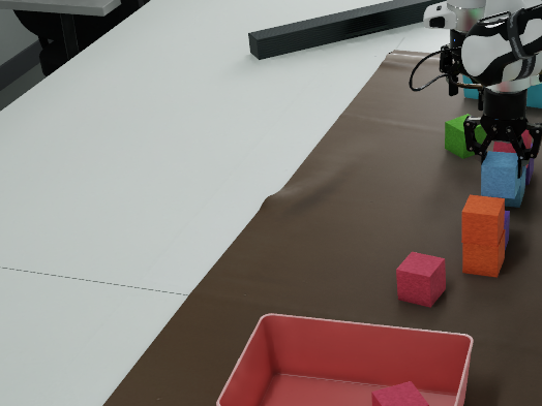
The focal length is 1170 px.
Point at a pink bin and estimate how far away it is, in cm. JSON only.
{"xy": [328, 383], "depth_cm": 178.3}
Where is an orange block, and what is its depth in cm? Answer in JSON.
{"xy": [487, 210], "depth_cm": 196.6}
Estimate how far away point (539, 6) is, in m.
1.703
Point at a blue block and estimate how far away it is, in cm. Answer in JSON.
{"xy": [504, 181], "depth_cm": 208.1}
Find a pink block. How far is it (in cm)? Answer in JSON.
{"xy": [428, 279], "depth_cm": 191.9}
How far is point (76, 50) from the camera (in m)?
3.515
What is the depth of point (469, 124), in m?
2.063
